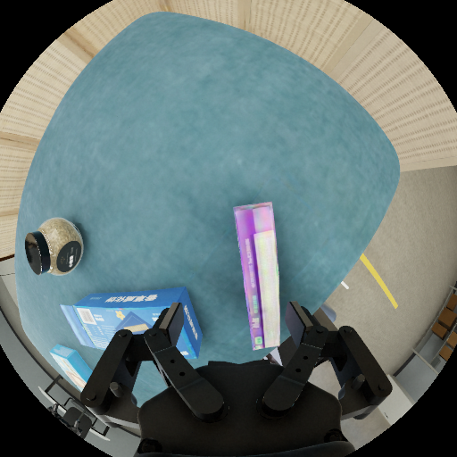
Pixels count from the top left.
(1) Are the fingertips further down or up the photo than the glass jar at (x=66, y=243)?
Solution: down
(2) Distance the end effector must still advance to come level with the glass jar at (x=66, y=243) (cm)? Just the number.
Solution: 5.6
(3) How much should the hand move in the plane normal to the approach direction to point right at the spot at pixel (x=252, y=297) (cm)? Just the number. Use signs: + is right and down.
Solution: [2.1, 1.5]
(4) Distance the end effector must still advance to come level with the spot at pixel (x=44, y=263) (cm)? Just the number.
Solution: 1.4
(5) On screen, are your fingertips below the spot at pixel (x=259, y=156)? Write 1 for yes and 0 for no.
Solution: 1
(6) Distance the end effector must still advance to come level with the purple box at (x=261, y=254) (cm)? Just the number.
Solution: 4.6
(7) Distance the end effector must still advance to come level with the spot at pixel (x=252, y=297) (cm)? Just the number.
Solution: 4.6
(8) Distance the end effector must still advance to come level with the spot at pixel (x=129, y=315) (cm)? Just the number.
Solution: 5.1
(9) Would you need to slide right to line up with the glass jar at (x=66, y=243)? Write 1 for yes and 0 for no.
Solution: 0
